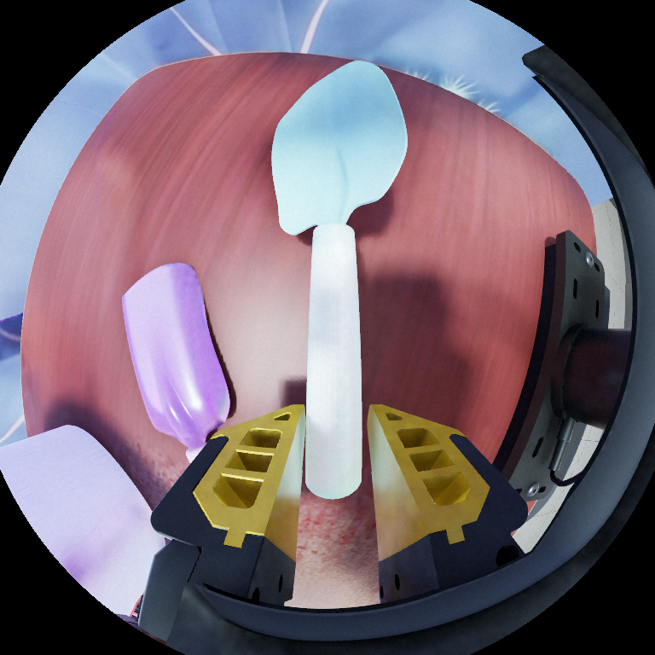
finger alignment to the purple pink scoop @ [152, 306] ... Left by 105 mm and up by 30 mm.
the purple pink scoop @ [152, 306] along-axis offset from the jaw tips ... 42 mm.
